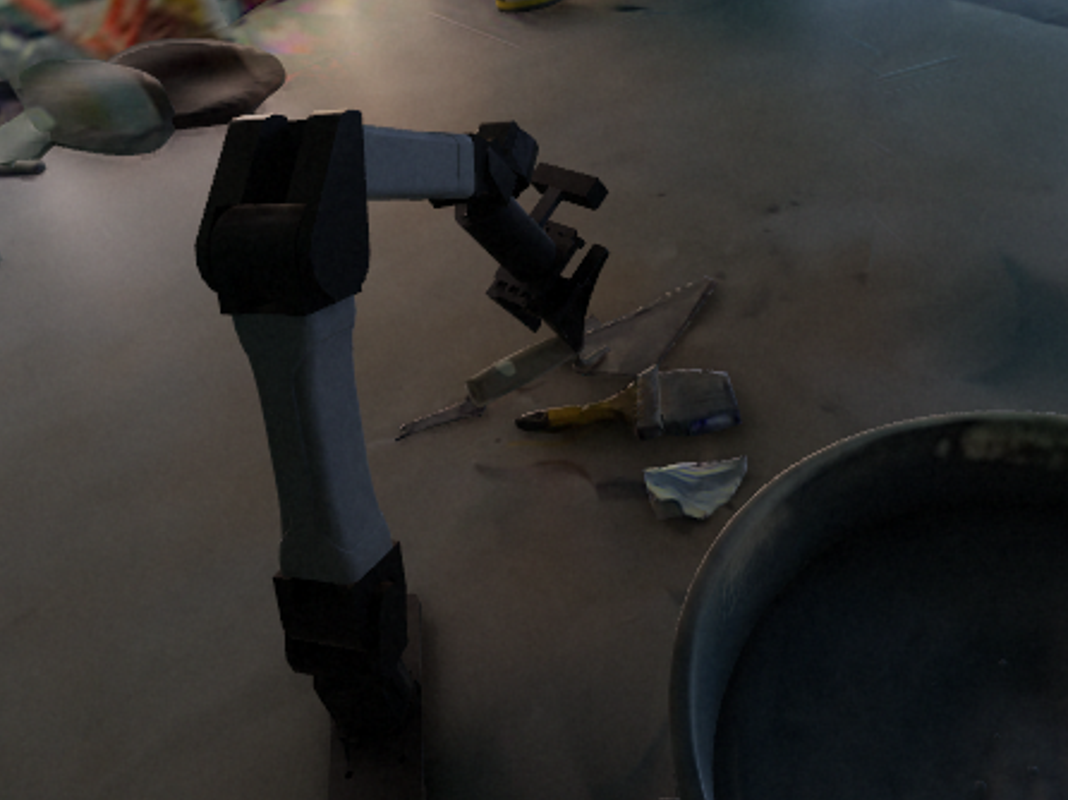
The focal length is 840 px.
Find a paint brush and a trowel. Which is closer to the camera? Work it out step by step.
Paint brush: at (710, 394), depth ~ 88.8 cm
Trowel: at (659, 334), depth ~ 101.0 cm
Depths: 88.8 < 101.0
Closer to the camera: paint brush
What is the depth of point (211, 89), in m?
2.282
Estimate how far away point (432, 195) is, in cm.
69.3
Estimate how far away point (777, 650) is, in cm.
39.4
